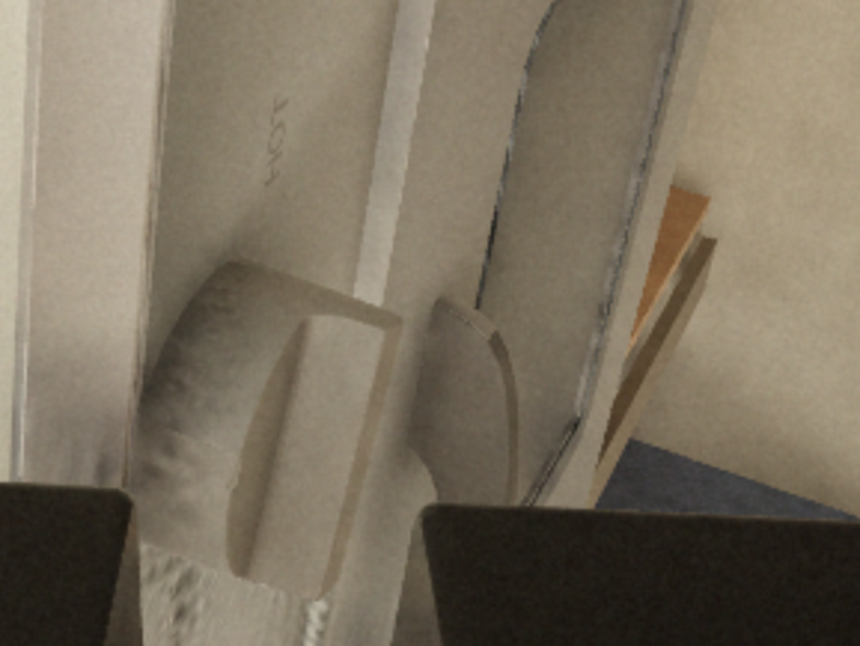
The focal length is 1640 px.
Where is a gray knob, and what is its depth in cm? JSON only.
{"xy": [272, 361], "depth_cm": 19.6}
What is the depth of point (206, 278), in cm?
20.7
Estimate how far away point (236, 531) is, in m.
0.201
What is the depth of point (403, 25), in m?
0.245
